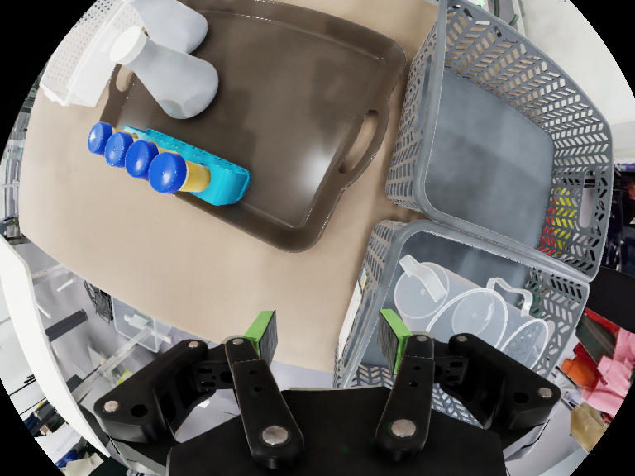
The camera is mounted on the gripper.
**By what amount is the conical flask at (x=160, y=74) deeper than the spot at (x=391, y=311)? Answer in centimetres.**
Approx. 2.9 centimeters

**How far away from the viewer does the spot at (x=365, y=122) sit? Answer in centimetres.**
Approx. 25.6 centimeters

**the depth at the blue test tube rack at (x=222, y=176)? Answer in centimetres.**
Approx. 21.1 centimeters

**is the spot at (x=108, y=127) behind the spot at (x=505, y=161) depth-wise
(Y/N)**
N

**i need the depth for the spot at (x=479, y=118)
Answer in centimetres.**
Approx. 24.4 centimeters

